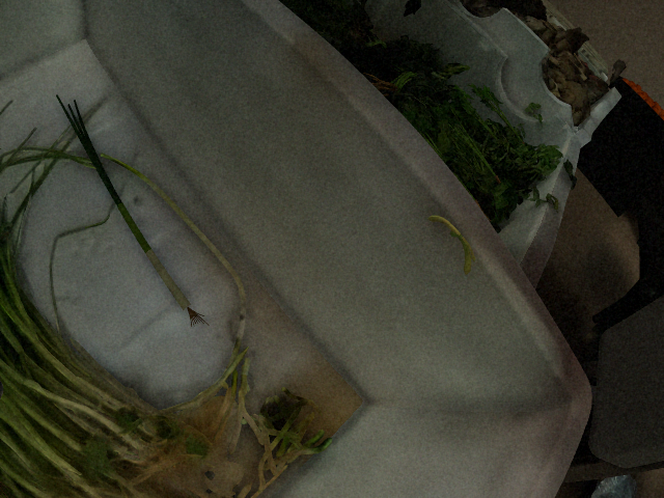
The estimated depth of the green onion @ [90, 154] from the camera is 0.260 m.
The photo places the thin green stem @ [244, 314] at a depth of 0.272 m.
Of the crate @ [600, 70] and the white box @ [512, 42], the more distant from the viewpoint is the crate.
